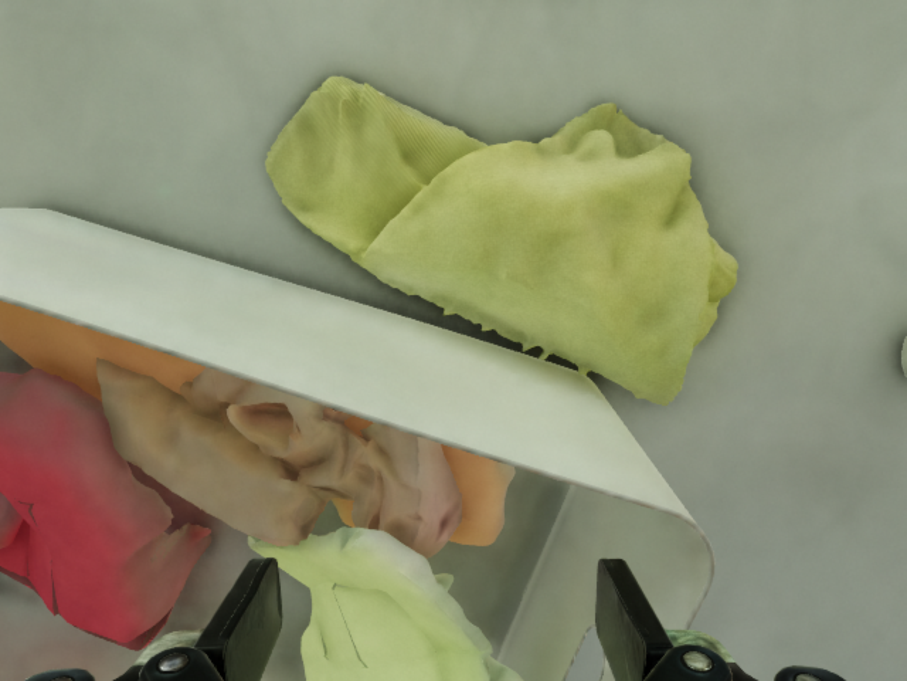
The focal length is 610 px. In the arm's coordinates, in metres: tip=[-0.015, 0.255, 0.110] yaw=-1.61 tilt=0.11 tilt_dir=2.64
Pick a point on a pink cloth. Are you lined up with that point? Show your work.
Pink cloth: pixel (61, 534)
Spot straight below the gripper: (463, 352)
Gap right in the picture: about -0.209 m
Gap up in the picture: about -0.078 m
Picture right, in the arm's axes = (cos(yaw), sin(yaw)) = (cos(-1.61), sin(-1.61)) = (-0.039, -0.999)
Picture up, in the arm's axes = (-sin(yaw), cos(yaw)) = (0.999, -0.039)
Move = gap right * picture right + gap up * picture up = -0.209 * (-0.039, -0.999) + (-0.078) * (0.999, -0.039) = (-0.070, 0.212) m
Target = tip + move = (-0.015, 0.255) + (-0.070, 0.212) = (-0.085, 0.467) m
Distance to move = sqrt((-0.070)^2 + 0.212^2) = 0.223 m
Lined up (within 0.02 m)? 0.223 >= 0.02, so no
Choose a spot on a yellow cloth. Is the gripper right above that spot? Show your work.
Yellow cloth: pixel (526, 257)
Spot straight below the gripper: (463, 352)
Gap right in the picture: about 0.031 m
Gap up in the picture: about 0.065 m
Picture right, in the arm's axes = (cos(yaw), sin(yaw)) = (cos(-1.61), sin(-1.61)) = (-0.039, -0.999)
Picture up, in the arm's axes = (-sin(yaw), cos(yaw)) = (0.999, -0.039)
Move = gap right * picture right + gap up * picture up = 0.031 * (-0.039, -0.999) + 0.065 * (0.999, -0.039) = (0.064, -0.034) m
Target = tip + move = (-0.015, 0.255) + (0.064, -0.034) = (0.049, 0.221) m
Distance to move = sqrt(0.064^2 + (-0.034)^2) = 0.072 m
Lined up (within 0.02 m)? 0.072 >= 0.02, so no
